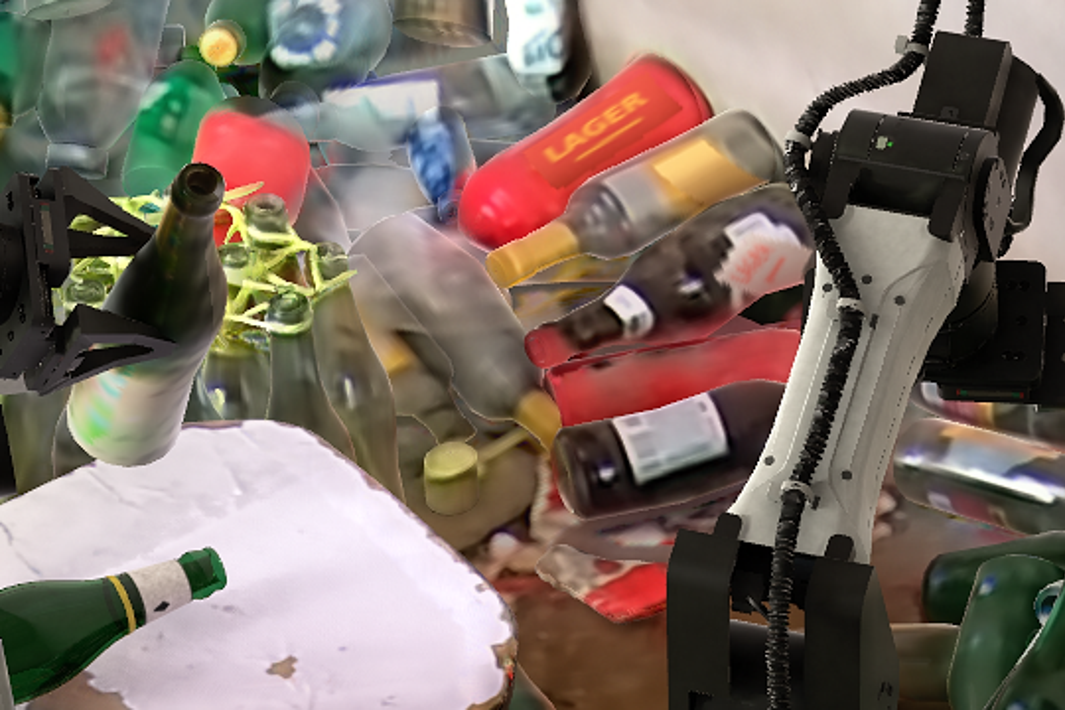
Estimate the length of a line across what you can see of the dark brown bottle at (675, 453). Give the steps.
Real size ≈ 6.6 cm
Opposite edges: (663, 406), (688, 500)
Size in pixels = √((688 − 663)² + (500 − 406)²) = 97 px
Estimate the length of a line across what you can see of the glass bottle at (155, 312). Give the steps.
Real size ≈ 6.6 cm
Opposite edges: (108, 294), (216, 337)
Size in pixels = √((216 − 108)² + (337 − 294)²) = 116 px
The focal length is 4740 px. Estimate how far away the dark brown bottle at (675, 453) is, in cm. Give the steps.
Depth = focal length × real size / size in pixels = 4740 × 6.6 / 97 = 322.5 cm
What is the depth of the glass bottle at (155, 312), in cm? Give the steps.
Depth = focal length × real size / size in pixels = 4740 × 6.6 / 116 = 269.7 cm
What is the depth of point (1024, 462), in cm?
314.6
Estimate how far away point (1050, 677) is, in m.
2.839
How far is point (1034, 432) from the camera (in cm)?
319.3
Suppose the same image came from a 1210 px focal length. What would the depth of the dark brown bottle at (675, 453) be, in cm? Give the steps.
Depth = focal length × real size / size in pixels = 1210 × 6.6 / 97 = 82.3 cm
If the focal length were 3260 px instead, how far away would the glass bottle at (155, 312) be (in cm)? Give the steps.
Depth = focal length × real size / size in pixels = 3260 × 6.6 / 116 = 185.5 cm
